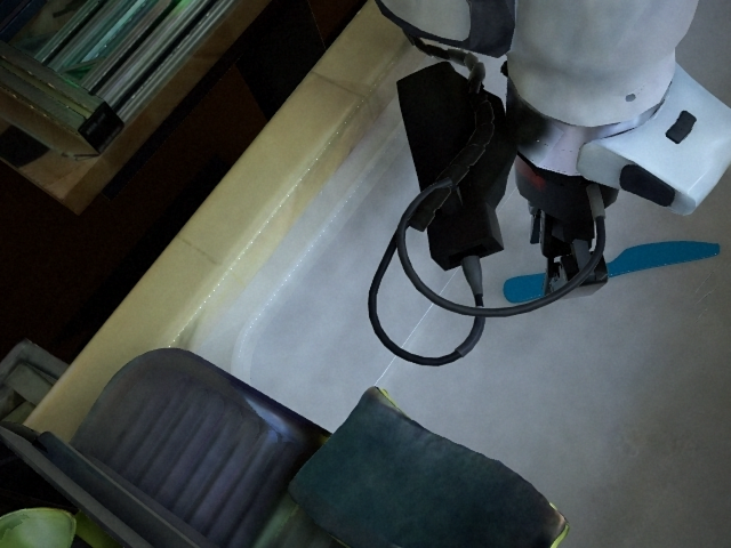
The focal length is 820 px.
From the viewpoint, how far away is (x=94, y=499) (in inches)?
14.10

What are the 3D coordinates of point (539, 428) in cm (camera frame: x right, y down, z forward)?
(13.4, 11.9, 62.8)

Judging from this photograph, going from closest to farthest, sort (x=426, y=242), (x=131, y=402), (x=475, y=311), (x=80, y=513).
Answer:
(x=80, y=513) < (x=475, y=311) < (x=131, y=402) < (x=426, y=242)

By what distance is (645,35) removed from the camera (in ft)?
1.22

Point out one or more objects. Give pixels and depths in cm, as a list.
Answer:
- blue plastic knife (635,260): 66.8 cm

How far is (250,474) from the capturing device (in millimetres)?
433

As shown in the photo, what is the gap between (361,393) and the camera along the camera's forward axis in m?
0.67

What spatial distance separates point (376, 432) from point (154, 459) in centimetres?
13.4

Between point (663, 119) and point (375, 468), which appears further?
point (663, 119)

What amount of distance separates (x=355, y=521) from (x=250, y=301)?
21.5 cm

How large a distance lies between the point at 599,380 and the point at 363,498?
1.005 ft

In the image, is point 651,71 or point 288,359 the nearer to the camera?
point 651,71

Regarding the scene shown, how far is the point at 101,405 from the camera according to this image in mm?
470

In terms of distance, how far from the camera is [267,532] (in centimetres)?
41.8

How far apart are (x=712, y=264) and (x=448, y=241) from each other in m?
0.30

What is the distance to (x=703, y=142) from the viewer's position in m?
0.44

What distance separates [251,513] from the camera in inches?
16.70

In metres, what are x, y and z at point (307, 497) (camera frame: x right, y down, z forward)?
(-0.028, 0.108, 0.396)
